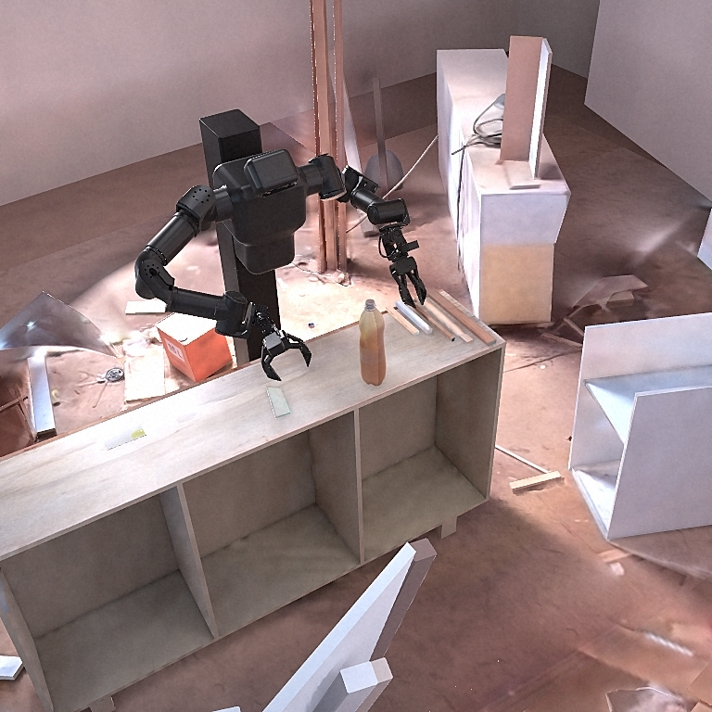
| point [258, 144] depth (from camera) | 2.77 meters |
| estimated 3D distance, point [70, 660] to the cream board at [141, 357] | 1.76 meters |
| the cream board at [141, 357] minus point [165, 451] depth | 1.80 meters |
